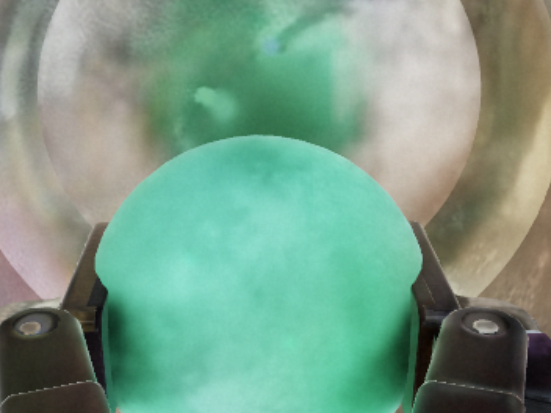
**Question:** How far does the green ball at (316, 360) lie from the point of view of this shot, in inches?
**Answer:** 4.8 in

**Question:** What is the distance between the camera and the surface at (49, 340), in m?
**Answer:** 0.111 m

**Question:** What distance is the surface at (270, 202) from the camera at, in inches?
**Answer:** 4.9 in

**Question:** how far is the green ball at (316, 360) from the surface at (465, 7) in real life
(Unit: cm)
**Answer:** 8.5 cm

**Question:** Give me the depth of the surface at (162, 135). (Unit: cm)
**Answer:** 18.1 cm

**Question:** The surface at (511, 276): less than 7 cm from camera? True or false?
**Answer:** False

